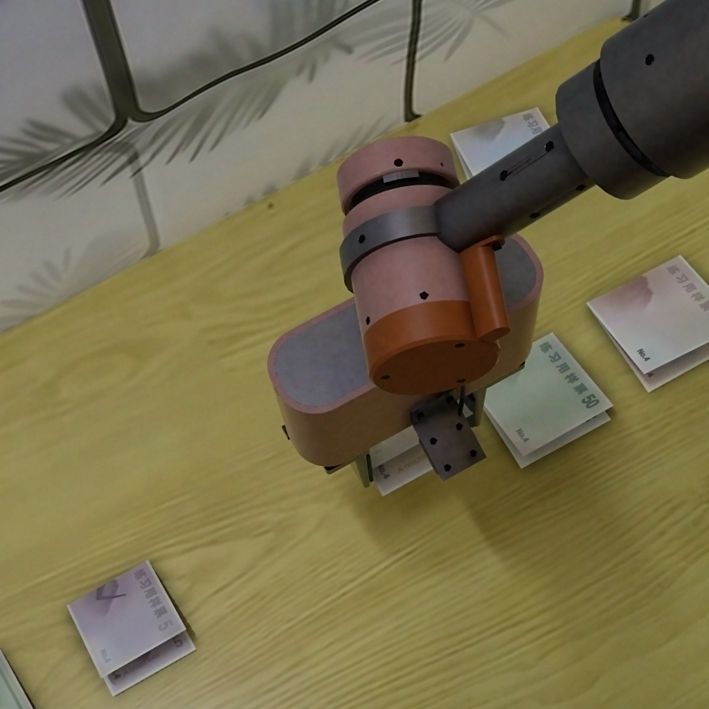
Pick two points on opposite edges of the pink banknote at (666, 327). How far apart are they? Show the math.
True size ≈ 7.4 cm
Edge pixels: (637, 276), (689, 369)
Size in the image = √((689 − 637)² + (369 − 276)²) = 107 px
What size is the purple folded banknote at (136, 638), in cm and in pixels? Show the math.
True size ≈ 6.6 cm
Edge pixels: (104, 583), (155, 672)
Size in the image = √((155 − 104)² + (672 − 583)²) = 103 px
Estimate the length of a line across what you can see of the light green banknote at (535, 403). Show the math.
True size ≈ 6.9 cm
Edge pixels: (496, 429), (585, 372)
Size in the image = √((585 − 496)² + (429 − 372)²) = 106 px
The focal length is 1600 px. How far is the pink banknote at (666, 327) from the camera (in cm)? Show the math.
Distance from the camera = focal length × true size ÷ size in the image = 1600 × 7.4 ÷ 107 = 110.7 cm
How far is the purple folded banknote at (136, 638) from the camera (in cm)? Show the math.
Distance from the camera = focal length × true size ÷ size in the image = 1600 × 6.6 ÷ 103 = 102.5 cm
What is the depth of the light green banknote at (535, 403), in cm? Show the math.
Distance from the camera = focal length × true size ÷ size in the image = 1600 × 6.9 ÷ 106 = 104.2 cm
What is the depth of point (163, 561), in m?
1.021
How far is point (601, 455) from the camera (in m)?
1.034
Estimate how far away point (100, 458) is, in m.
1.051
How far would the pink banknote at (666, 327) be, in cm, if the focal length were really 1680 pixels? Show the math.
Distance from the camera = focal length × true size ÷ size in the image = 1680 × 7.4 ÷ 107 = 116.2 cm
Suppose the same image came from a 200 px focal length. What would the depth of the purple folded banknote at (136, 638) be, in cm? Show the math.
Distance from the camera = focal length × true size ÷ size in the image = 200 × 6.6 ÷ 103 = 12.8 cm
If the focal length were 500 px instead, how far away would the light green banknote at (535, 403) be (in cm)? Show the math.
Distance from the camera = focal length × true size ÷ size in the image = 500 × 6.9 ÷ 106 = 32.5 cm
